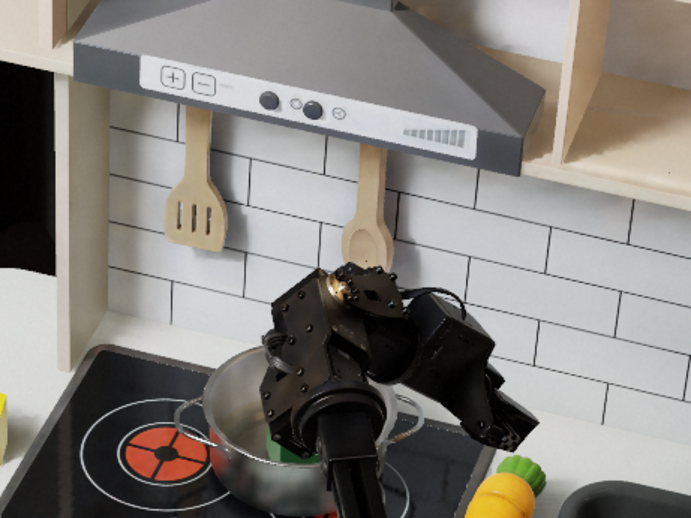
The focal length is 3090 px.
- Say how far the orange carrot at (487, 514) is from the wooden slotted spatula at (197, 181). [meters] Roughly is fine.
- 0.3 m.
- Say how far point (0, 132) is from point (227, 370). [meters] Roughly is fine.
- 1.1 m.
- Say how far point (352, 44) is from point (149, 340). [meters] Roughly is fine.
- 0.3 m.
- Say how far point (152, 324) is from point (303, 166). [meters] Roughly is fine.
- 0.2 m.
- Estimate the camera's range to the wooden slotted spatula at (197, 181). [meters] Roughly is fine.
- 1.9 m.
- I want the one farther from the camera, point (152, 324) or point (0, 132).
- Point (0, 132).
